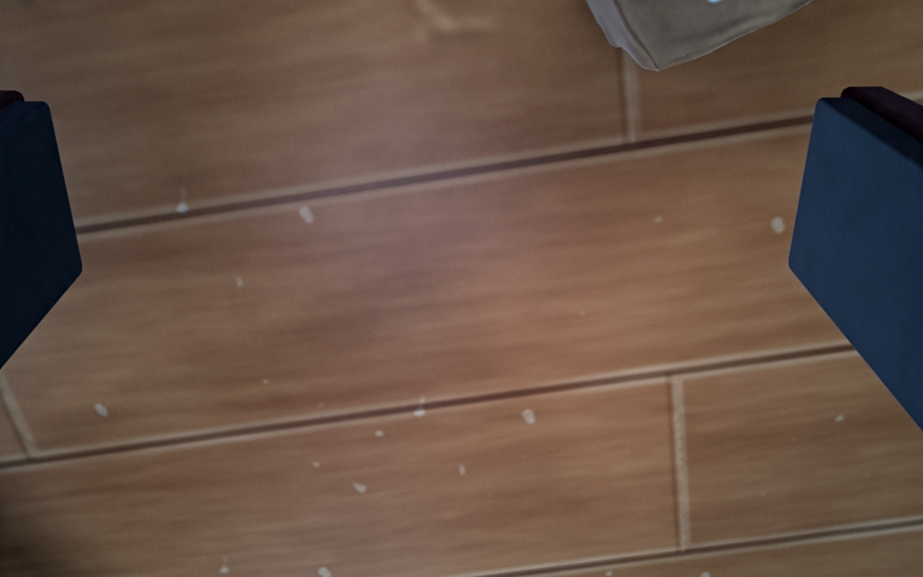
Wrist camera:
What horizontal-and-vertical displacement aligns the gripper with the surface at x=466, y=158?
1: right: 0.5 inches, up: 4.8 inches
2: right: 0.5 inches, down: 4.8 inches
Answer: 2
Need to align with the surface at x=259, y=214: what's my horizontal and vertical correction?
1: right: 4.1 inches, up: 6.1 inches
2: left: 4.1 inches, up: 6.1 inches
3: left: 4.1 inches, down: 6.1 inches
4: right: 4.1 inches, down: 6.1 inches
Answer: 3
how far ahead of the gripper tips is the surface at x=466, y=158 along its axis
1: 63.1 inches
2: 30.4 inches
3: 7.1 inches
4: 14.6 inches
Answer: 4
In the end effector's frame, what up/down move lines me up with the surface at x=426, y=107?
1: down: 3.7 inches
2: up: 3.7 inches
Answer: 1
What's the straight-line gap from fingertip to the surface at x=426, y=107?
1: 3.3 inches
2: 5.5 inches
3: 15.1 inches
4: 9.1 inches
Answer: 3
